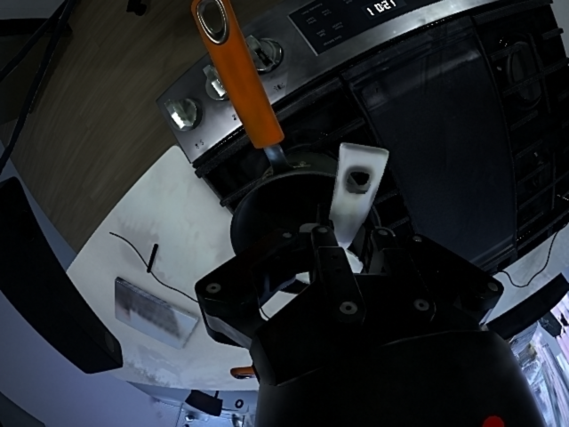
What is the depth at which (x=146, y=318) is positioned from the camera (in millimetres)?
628

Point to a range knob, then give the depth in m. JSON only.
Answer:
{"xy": [188, 109], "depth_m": 0.327}

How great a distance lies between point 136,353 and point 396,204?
118.6cm

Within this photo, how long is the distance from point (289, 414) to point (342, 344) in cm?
3.3

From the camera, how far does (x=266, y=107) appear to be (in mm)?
177

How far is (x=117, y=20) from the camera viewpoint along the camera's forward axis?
0.897 meters

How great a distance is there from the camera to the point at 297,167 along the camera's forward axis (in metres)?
0.244

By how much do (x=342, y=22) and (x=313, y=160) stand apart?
0.207m

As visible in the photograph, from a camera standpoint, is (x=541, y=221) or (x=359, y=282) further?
(x=541, y=221)

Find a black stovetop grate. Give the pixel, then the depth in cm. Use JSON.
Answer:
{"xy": [475, 20], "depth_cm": 19.6}

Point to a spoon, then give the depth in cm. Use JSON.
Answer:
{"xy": [349, 196], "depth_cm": 12.2}

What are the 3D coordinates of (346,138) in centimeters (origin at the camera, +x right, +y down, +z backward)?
(9.7, -11.8, -36.7)

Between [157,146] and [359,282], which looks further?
[157,146]

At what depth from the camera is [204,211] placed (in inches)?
16.91

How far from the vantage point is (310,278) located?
123 millimetres

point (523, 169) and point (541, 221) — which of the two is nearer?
point (523, 169)

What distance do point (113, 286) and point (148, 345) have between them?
35.6 cm

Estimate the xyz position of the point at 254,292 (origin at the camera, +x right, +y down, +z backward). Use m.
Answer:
(-0.010, 0.027, -0.081)

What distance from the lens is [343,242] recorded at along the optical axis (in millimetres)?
161

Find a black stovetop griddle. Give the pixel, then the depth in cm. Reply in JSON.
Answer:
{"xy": [465, 149], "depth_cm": 30.5}

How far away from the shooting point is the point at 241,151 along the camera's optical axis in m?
0.372
